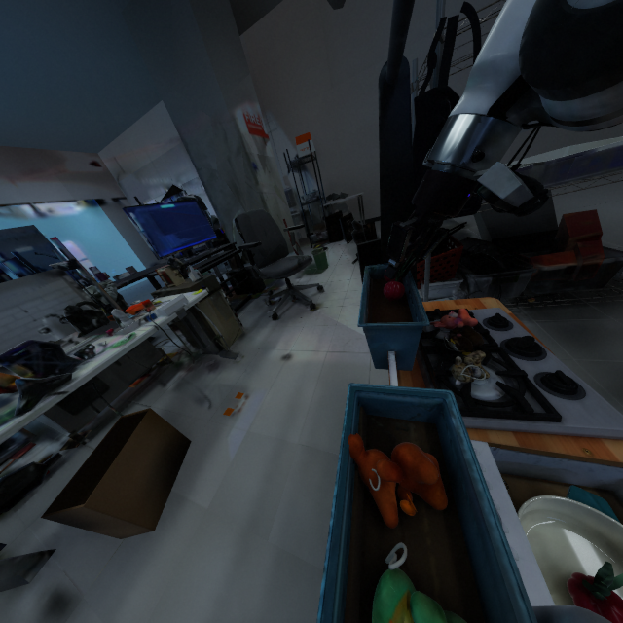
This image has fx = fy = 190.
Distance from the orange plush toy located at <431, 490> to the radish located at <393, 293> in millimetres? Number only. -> 296
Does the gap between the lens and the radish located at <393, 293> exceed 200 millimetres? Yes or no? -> yes
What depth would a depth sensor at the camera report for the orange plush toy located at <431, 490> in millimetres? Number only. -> 144
